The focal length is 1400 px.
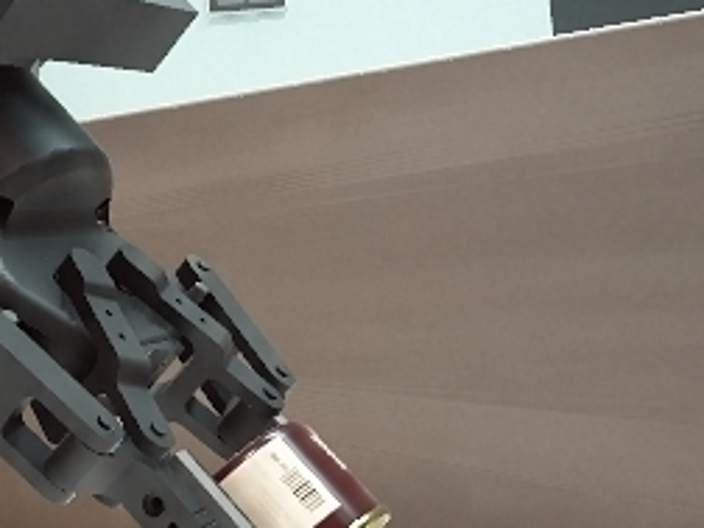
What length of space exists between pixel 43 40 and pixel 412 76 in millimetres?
417

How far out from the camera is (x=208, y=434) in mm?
424

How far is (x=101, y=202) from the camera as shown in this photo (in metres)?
0.441

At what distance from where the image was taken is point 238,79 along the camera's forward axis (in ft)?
7.022

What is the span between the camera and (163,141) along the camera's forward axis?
846 mm

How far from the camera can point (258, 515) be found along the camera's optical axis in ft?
1.195

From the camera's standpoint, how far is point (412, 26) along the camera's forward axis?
2221mm

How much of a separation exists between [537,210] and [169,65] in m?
1.430

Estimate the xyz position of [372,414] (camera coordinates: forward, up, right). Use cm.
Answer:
(80.4, -8.6, 1.2)

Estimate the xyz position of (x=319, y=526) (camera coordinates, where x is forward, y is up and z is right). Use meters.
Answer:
(0.364, -0.068, -0.009)

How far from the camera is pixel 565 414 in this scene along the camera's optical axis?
76.0 centimetres

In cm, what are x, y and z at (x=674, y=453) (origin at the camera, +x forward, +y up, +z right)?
(73.8, -9.9, 16.7)

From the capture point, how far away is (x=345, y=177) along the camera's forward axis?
80.1 centimetres

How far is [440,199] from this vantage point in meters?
0.779
